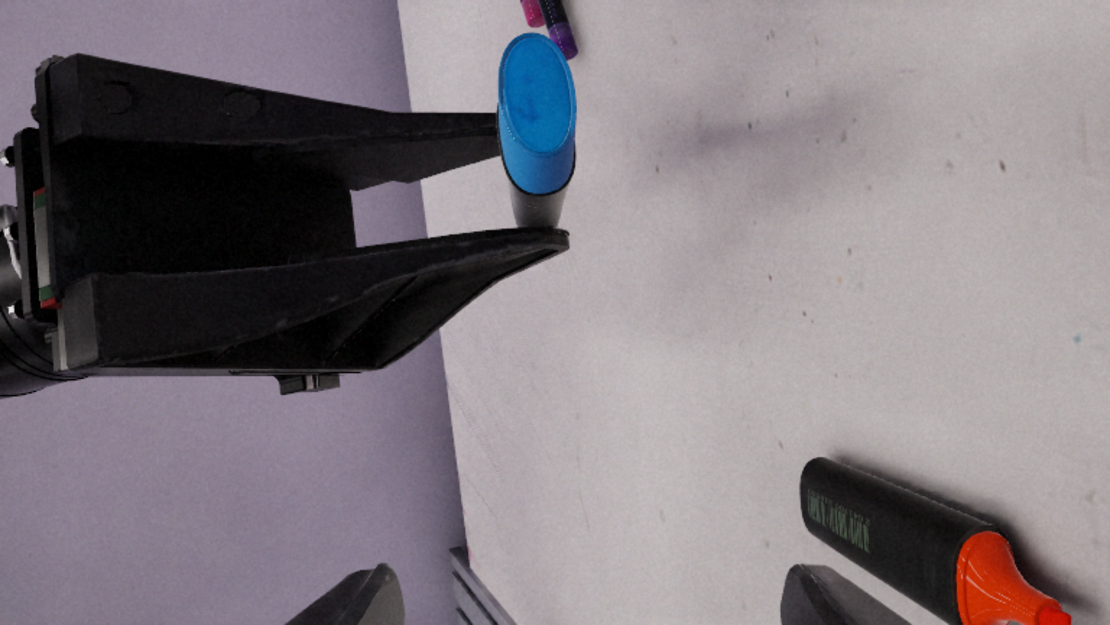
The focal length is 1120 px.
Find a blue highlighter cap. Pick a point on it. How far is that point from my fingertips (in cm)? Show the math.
Where the fingertips would meet: pixel (586, 560), depth ≈ 14.3 cm
Blue highlighter cap: pixel (544, 119), depth ≈ 22.5 cm
Ahead = object depth - fingertip depth = 22.5 - 14.3 = 8.2 cm
Right of the fingertips ≈ -0.6 cm
Down from the fingertips ≈ -7.0 cm
Distance = √(ahead² + right² + down²) = √(8.2² + (-0.6)² + (-7.0)²) = 10.8 cm
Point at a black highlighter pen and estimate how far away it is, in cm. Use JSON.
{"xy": [958, 544], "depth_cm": 26.0}
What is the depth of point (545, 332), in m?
0.57
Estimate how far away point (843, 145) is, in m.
0.30
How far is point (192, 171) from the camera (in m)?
0.30
